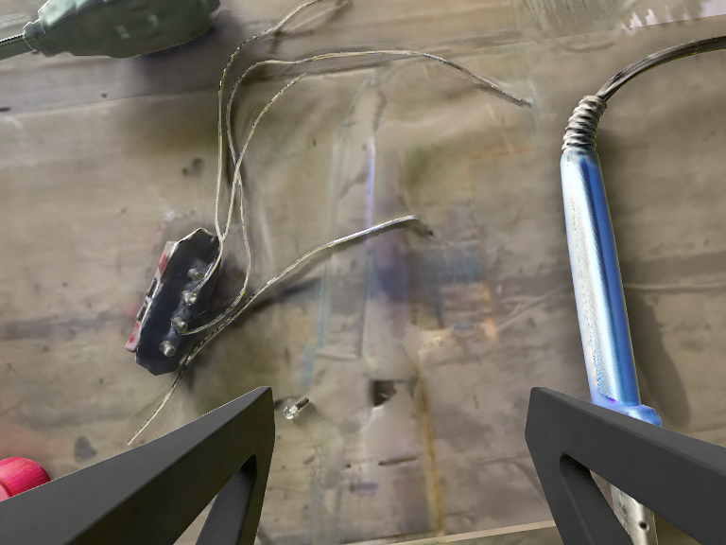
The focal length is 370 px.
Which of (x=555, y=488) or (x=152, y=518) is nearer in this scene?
(x=152, y=518)

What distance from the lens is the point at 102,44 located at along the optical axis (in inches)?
5.83

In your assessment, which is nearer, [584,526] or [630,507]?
[584,526]

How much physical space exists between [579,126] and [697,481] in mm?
140

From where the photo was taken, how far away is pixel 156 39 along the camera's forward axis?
155mm

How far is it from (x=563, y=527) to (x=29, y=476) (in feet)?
0.594

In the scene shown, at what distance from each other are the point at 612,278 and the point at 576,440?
88 millimetres

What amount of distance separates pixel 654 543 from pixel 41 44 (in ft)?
0.910

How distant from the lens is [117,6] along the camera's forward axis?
0.452ft

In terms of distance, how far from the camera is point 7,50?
0.140 metres

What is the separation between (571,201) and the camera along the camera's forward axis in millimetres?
144

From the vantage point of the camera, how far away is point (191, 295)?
0.135 meters

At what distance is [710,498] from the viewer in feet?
0.139

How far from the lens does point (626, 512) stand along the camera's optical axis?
0.122m

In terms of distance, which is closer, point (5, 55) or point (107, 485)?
point (107, 485)

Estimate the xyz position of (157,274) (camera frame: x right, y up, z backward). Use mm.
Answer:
(-80, -1, -143)

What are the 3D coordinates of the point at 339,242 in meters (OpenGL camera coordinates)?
(-0.010, 0.012, -0.153)
